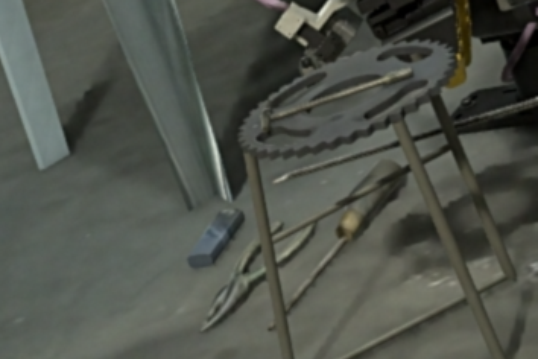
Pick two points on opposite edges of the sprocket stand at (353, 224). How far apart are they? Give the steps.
True span ≈ 17.2 cm
Endpoints: (260, 243), (484, 198)
Span in the image = √((484 - 260)² + (243 - 198)²) = 228 px
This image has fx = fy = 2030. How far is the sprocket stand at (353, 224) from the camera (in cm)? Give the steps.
Depth = focal length · true span / span in the image = 2030 · 17.2 / 228 = 153.1 cm
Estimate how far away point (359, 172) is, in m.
1.812
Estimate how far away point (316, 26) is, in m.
1.575
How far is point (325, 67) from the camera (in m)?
1.461
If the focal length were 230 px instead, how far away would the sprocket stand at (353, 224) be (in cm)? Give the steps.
Depth = focal length · true span / span in the image = 230 · 17.2 / 228 = 17.4 cm
